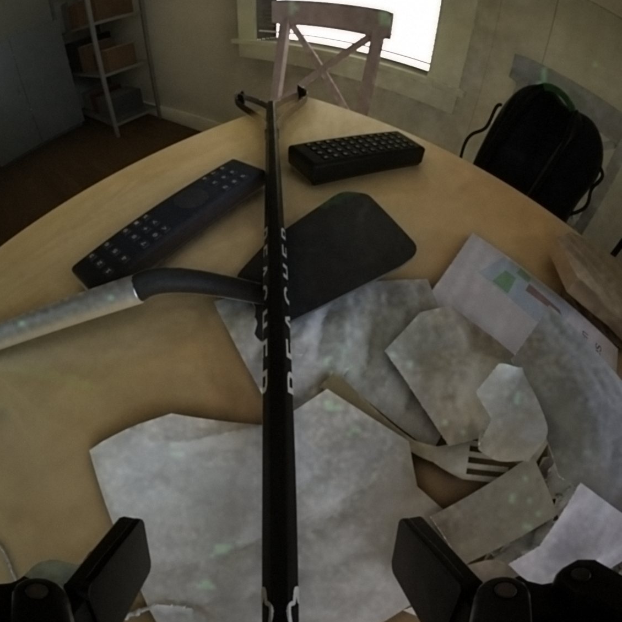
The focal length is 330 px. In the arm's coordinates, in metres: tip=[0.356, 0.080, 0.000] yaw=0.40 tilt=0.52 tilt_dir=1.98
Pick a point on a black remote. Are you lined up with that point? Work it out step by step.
Black remote: at (135, 247)
Spot straight below the gripper: (271, 532)
Gap right in the picture: about -0.102 m
Gap up in the picture: about 0.182 m
Picture right, in the arm's axes = (cos(yaw), sin(yaw)) = (cos(0.40), sin(0.40)) = (0.921, 0.389)
Picture up, in the arm's axes = (-sin(yaw), cos(yaw)) = (-0.389, 0.921)
Move = gap right * picture right + gap up * picture up = -0.102 * (0.921, 0.389) + 0.182 * (-0.389, 0.921) = (-0.165, 0.128) m
Target = tip + move = (0.356, 0.080) + (-0.165, 0.128) = (0.191, 0.208) m
Length of the move = sqrt((-0.165)^2 + 0.128^2) = 0.209 m
Lined up (within 0.02 m)? 0.209 >= 0.02, so no
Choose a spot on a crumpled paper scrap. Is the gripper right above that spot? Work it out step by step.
Crumpled paper scrap: at (481, 374)
Spot straight below the gripper: (271, 532)
Gap right in the picture: about 0.121 m
Gap up in the picture: about 0.070 m
Picture right, in the arm's axes = (cos(yaw), sin(yaw)) = (cos(0.40), sin(0.40)) = (0.921, 0.389)
Picture up, in the arm's axes = (-sin(yaw), cos(yaw)) = (-0.389, 0.921)
Move = gap right * picture right + gap up * picture up = 0.121 * (0.921, 0.389) + 0.070 * (-0.389, 0.921) = (0.084, 0.112) m
Target = tip + move = (0.356, 0.080) + (0.084, 0.112) = (0.440, 0.192) m
Length of the move = sqrt(0.084^2 + 0.112^2) = 0.140 m
Lined up (within 0.02 m)? 0.140 >= 0.02, so no
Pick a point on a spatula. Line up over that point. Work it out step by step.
Spatula: at (328, 246)
Spot straight below the gripper: (271, 532)
Gap right in the picture: about 0.041 m
Gap up in the picture: about 0.177 m
Picture right, in the arm's axes = (cos(yaw), sin(yaw)) = (cos(0.40), sin(0.40)) = (0.921, 0.389)
Picture up, in the arm's axes = (-sin(yaw), cos(yaw)) = (-0.389, 0.921)
Move = gap right * picture right + gap up * picture up = 0.041 * (0.921, 0.389) + 0.177 * (-0.389, 0.921) = (-0.031, 0.179) m
Target = tip + move = (0.356, 0.080) + (-0.031, 0.179) = (0.325, 0.259) m
Length of the move = sqrt((-0.031)^2 + 0.179^2) = 0.182 m
Lined up before moving (within 0.02 m)? 0.182 >= 0.02, so no
